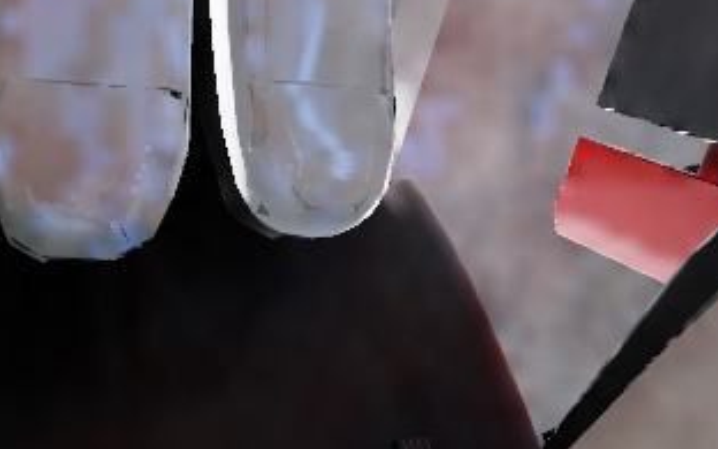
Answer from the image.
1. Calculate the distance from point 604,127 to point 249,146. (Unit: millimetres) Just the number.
235
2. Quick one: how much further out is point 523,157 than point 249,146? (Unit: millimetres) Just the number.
193
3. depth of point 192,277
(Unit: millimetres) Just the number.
96
